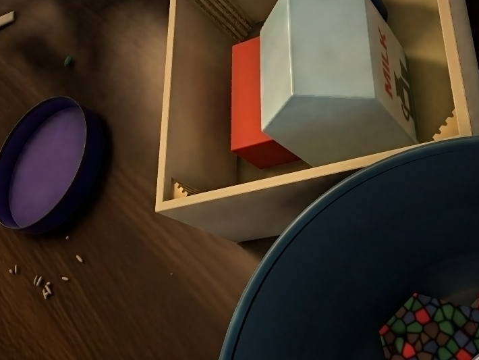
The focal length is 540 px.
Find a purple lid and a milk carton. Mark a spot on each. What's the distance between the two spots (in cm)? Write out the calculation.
Purple lid: pixel (54, 188), depth ≈ 35.7 cm
Milk carton: pixel (354, 105), depth ≈ 19.9 cm
Gap across the image ≈ 18.2 cm
Depth gap = 35.7 - 19.9 = 15.8 cm
Distance = √(gap across the image² + depth gap²) = √(18.2² + 15.8²) = 24.1 cm
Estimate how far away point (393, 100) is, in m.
0.216
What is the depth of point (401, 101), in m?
0.226
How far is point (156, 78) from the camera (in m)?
0.351
